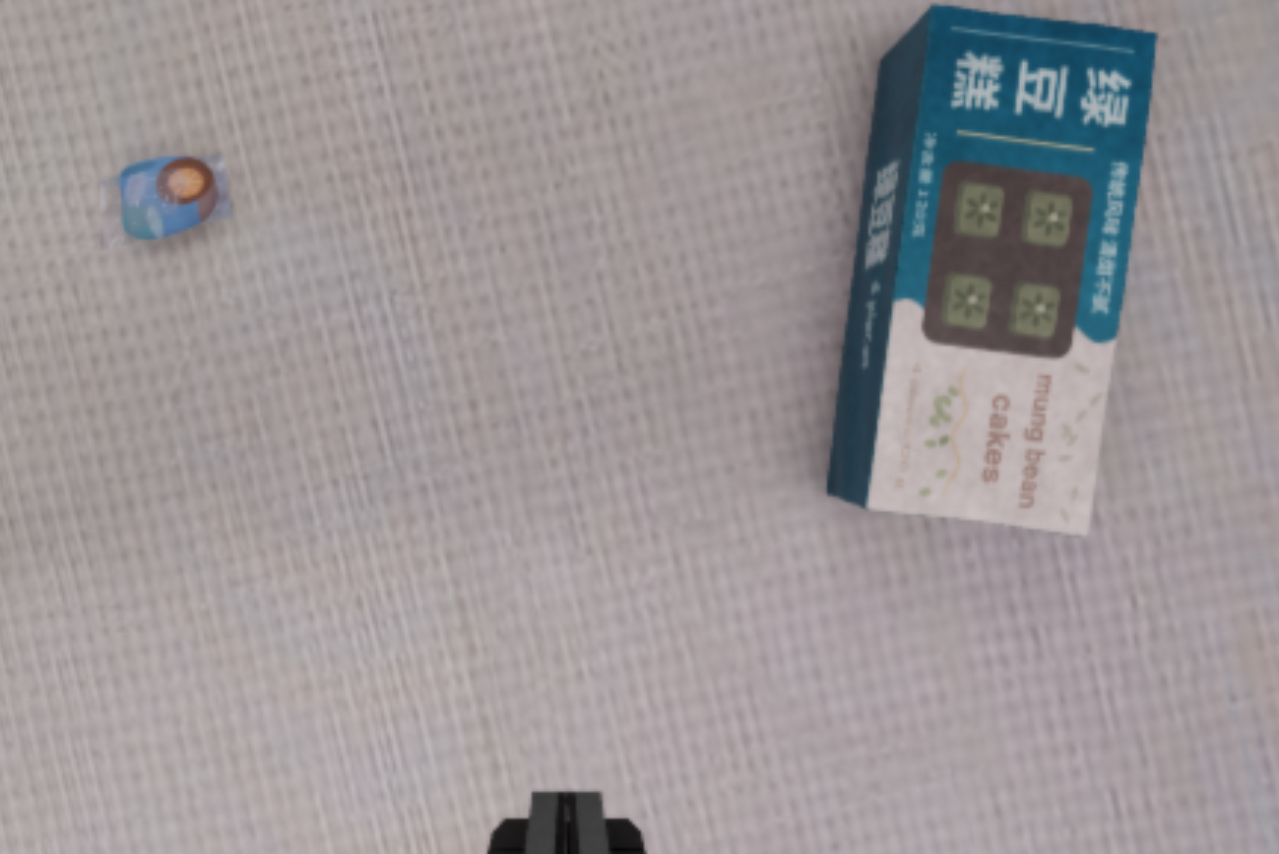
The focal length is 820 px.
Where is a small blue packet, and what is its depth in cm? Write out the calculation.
Location: (190, 202)
Edges: (100, 211), (227, 182)
Size in the image = √((227 − 100)² + (211 − 182)²) = 130 px
Real size ≈ 6.1 cm
Distance from the camera = focal length × real size / size in the image = 820 × 6.1 / 130 = 38.5 cm
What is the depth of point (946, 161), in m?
0.34
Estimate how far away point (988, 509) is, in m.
0.34
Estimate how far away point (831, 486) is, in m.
0.38
